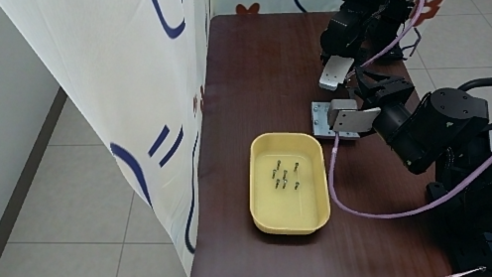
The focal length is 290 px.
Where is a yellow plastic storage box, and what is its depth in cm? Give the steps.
Location: (306, 215)
Edges: (250, 183), (327, 183)
Size in pixels = 327 - 250 = 77 px
Physical size ≈ 16.1 cm
Depth = focal length · physical size / size in pixels = 290 · 16.1 / 77 = 60.6 cm
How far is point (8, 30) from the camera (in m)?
1.461
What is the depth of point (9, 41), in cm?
146.7
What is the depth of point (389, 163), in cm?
69.9
